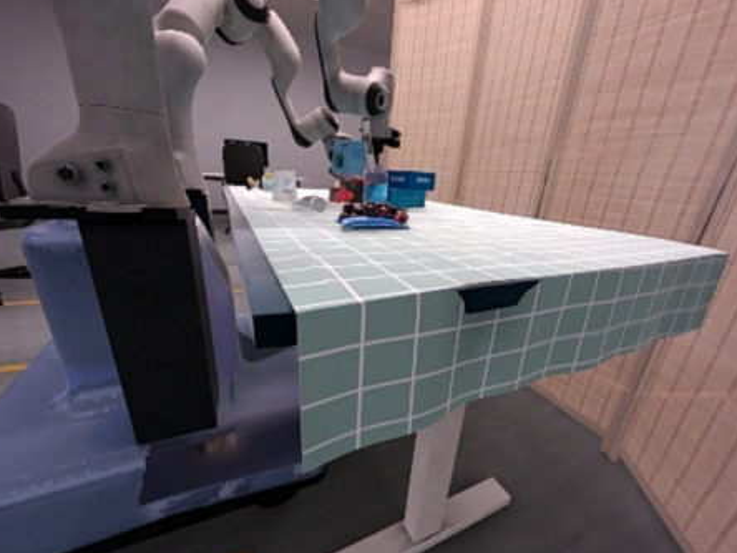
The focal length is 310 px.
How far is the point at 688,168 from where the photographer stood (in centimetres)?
82.8

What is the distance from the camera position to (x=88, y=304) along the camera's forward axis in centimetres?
63.9

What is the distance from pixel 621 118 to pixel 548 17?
1.623 ft

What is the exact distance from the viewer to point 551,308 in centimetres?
32.3

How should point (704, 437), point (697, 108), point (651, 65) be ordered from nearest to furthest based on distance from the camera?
point (704, 437) → point (697, 108) → point (651, 65)

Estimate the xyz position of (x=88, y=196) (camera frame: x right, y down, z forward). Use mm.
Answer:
(-411, -113, 471)

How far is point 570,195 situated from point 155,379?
4.349 ft

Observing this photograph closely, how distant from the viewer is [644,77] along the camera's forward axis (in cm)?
90.7

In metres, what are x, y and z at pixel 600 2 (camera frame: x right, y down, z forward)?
(0.718, -0.838, 1.001)

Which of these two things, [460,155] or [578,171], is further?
[460,155]

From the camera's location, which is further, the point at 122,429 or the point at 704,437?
the point at 704,437

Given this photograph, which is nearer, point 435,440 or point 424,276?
point 424,276

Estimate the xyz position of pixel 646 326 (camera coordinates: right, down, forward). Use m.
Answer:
(0.392, 0.073, 0.428)

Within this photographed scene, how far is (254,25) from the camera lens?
1036 mm

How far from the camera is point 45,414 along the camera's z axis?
65.7 cm

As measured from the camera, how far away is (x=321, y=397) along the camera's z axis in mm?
216

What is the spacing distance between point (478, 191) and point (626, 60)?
2.138 feet

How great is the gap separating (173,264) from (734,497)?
3.954 feet

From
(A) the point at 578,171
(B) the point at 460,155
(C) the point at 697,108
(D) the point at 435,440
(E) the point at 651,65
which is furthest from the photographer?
(B) the point at 460,155

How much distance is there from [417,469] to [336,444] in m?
0.55

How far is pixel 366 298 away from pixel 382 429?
119 mm

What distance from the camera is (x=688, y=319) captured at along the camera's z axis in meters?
0.48

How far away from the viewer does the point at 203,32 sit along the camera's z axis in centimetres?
92.7
